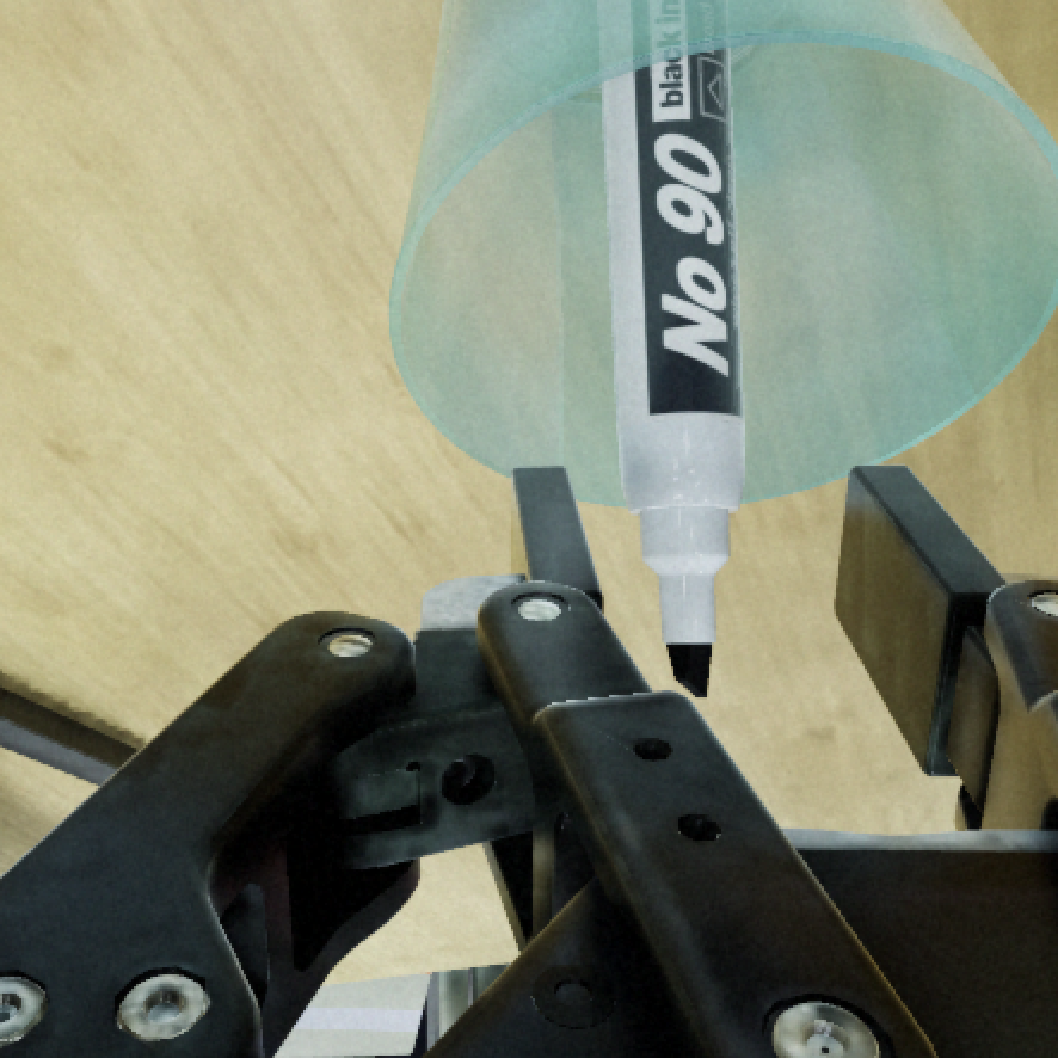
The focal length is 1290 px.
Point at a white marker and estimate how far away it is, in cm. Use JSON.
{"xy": [653, 376], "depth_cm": 16.7}
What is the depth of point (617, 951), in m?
0.08
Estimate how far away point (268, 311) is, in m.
0.27
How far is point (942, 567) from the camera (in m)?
0.13
